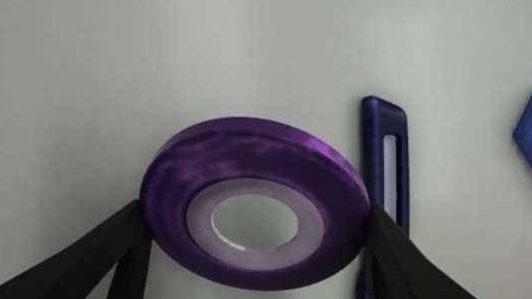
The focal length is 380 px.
the purple tape roll at column 179, row 171 camera depth = 0.096 meters.
the purple tape roll at column 179, row 171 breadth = 0.066 meters.
